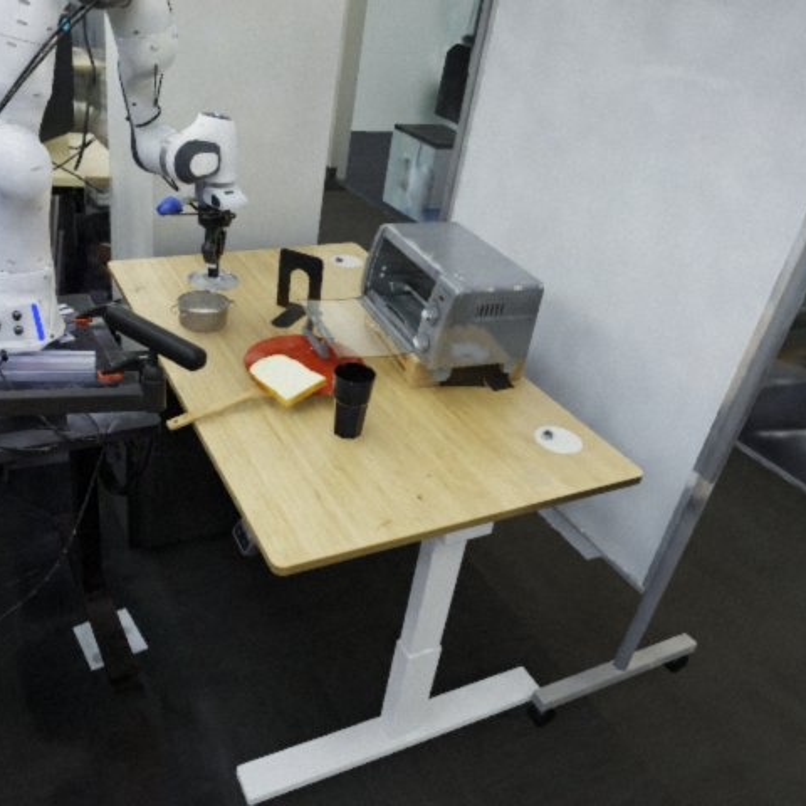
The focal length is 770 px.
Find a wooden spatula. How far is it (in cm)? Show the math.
Location: (244, 397)
Opposite edges: (166, 424), (264, 391)
Apparent span = sqrt((264 - 166)^2 + (424 - 391)^2) = 103 px
Real span: about 20.2 cm
Depth = focal length * real span / apparent span = 770 * 20.2 / 103 = 151.0 cm
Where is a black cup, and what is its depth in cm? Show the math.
Location: (348, 420)
Opposite edges: (347, 438), (356, 362)
Apparent span = sqrt((356 - 347)^2 + (438 - 362)^2) = 77 px
Real span: about 14.1 cm
Depth = focal length * real span / apparent span = 770 * 14.1 / 77 = 141.0 cm
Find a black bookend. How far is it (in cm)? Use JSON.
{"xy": [298, 259], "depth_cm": 181.8}
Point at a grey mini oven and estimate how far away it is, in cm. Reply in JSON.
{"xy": [464, 291], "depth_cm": 147.0}
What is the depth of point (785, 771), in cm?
174.5
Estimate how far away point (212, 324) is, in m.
1.736
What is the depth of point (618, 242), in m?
1.680
